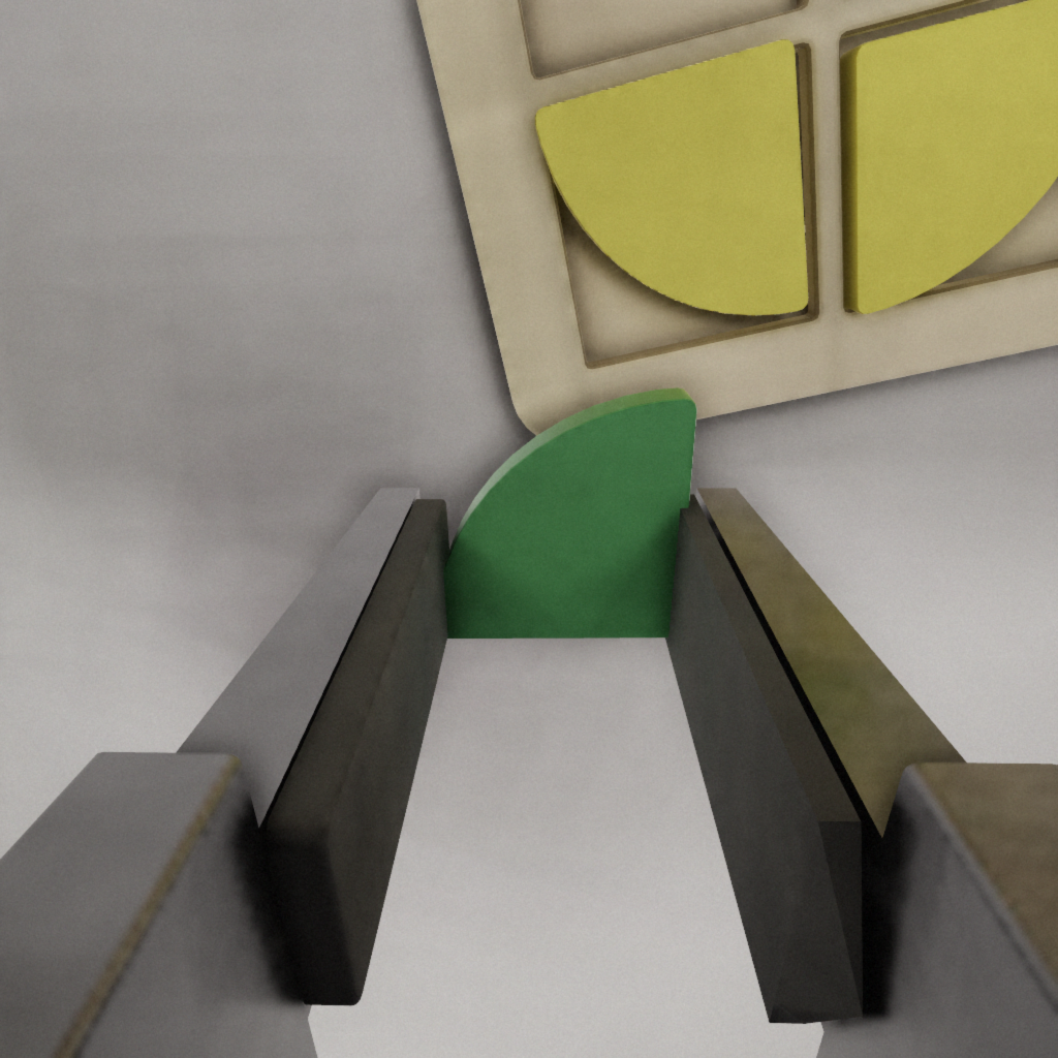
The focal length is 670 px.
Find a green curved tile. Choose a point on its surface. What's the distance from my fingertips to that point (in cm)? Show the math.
Where the fingertips would meet: pixel (556, 557), depth: about 7.3 cm
Green curved tile: pixel (550, 505), depth: about 6.5 cm
Forward = object depth - fingertip depth = 6.5 - 7.3 = -0.8 cm
Right of the fingertips: about -0.1 cm
Down from the fingertips: about -0.5 cm
Total distance = sqrt(forward^2 + right^2 + down^2) = sqrt((-0.8)^2 + (-0.1)^2 + (-0.5)^2) = 0.9 cm
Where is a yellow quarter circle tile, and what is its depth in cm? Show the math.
Pixel: (655, 144)
Edges: (585, 232), (801, 171)
Size in the image = sqrt((801 - 585)^2 + (232 - 171)^2) = 224 px
True size: about 2.3 cm
Depth = focal length * true size / size in the image = 670 * 2.3 / 224 = 6.9 cm
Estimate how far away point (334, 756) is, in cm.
3.7
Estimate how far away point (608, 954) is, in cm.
14.0
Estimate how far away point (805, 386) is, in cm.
8.0
